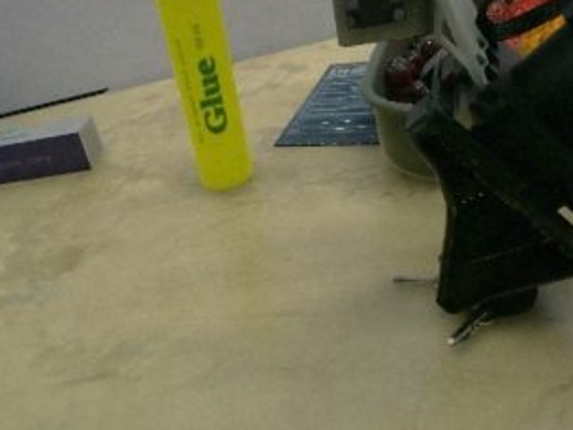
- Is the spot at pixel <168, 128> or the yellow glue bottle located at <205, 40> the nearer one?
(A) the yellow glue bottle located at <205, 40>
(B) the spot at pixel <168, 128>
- A
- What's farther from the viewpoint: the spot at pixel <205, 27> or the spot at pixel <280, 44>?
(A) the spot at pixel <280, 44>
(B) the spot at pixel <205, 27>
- A
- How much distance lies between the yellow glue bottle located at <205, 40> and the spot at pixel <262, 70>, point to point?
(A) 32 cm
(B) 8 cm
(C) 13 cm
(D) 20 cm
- A
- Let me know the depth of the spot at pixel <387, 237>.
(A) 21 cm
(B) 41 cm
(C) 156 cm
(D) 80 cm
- B
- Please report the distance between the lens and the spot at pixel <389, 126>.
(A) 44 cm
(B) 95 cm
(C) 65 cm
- A
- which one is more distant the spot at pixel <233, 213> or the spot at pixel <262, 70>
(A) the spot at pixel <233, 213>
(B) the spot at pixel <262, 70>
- B
